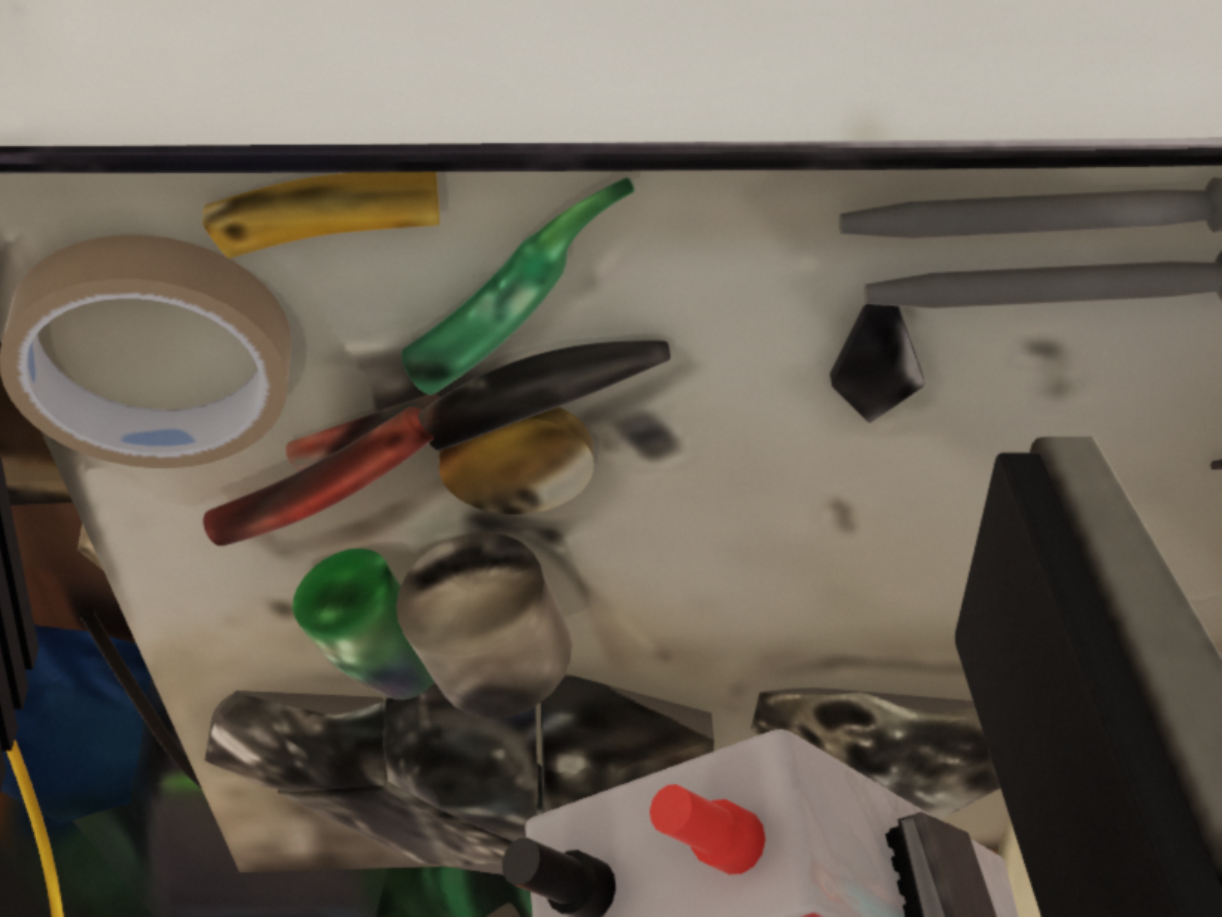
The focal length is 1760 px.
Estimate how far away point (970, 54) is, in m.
0.452
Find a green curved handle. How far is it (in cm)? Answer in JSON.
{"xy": [450, 339], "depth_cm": 53.5}
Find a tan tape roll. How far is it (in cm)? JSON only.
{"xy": [114, 269], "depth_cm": 51.3}
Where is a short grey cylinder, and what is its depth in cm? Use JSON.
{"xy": [461, 619], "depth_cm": 60.7}
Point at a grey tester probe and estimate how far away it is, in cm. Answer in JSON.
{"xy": [970, 285], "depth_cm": 52.5}
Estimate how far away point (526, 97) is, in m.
0.452
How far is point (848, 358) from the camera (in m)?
0.554
